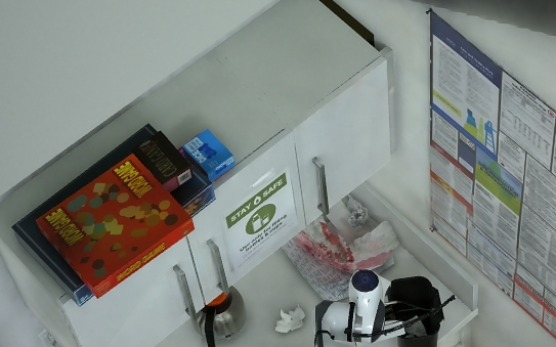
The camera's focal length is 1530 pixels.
The red game box @ <127, 224> appears at a camera distance of 11.2 feet.
Looking through the camera, the steel coffee pot @ <213, 326> is about 14.0 feet away.
As far as I can tell, the cabinet door @ <348, 124> is 12.6 feet from the camera.
